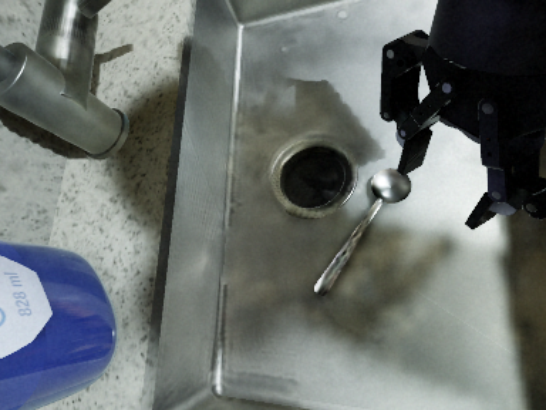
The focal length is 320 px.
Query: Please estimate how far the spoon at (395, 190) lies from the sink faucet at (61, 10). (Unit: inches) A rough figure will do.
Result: 15
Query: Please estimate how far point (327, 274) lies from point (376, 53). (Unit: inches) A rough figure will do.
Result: 12
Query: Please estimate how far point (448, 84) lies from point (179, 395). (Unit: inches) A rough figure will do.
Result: 13
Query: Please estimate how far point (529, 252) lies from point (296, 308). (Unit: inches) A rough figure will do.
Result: 9
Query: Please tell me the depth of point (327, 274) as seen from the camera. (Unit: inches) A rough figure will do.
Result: 14
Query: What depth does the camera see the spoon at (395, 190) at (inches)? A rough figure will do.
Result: 15
